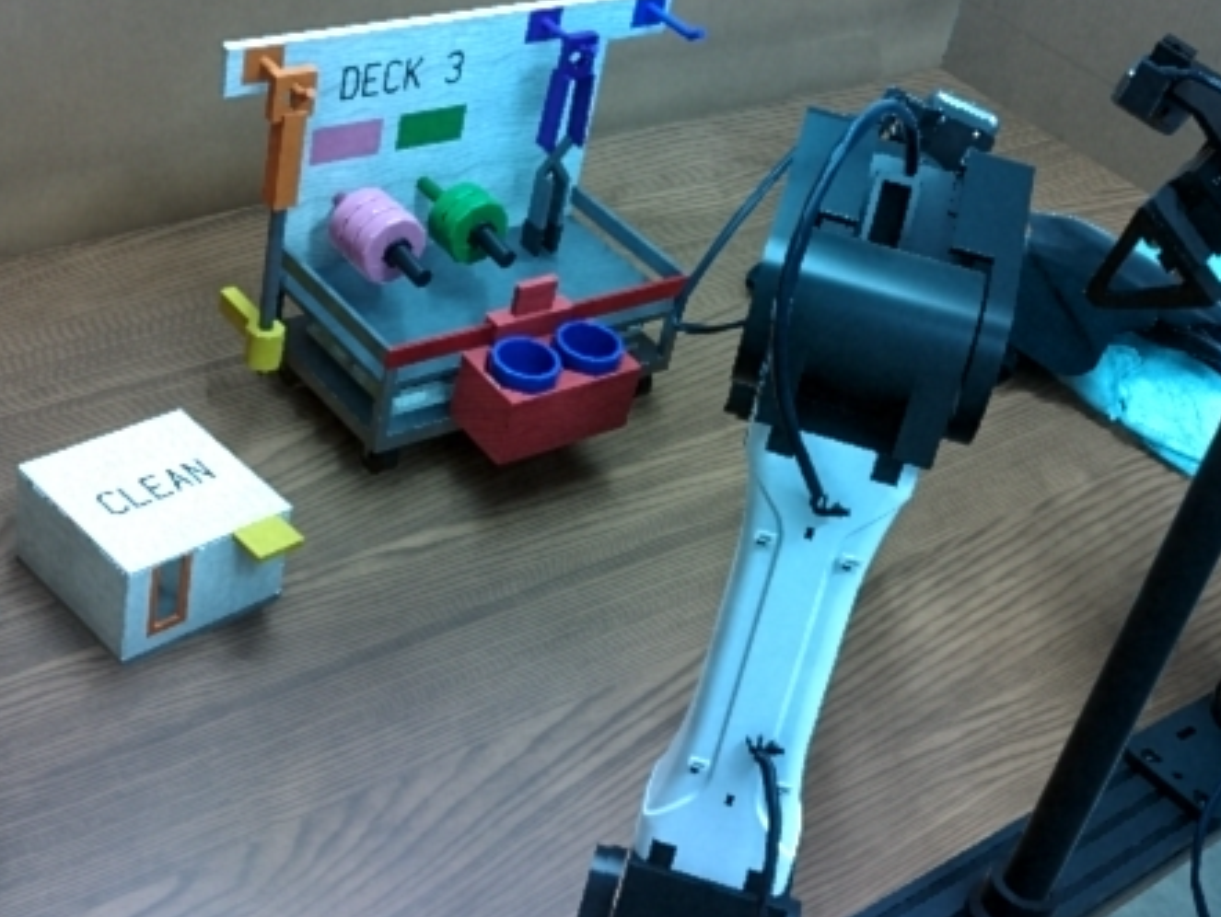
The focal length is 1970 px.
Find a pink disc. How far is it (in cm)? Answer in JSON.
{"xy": [388, 222], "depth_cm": 119.7}
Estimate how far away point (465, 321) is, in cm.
125.4
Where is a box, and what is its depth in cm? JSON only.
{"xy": [114, 509], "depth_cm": 105.9}
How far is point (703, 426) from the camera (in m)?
1.354
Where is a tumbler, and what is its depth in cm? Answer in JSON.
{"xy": [592, 349], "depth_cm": 125.3}
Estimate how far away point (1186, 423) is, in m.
1.434
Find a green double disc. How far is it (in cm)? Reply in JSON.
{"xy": [457, 252], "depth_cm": 124.7}
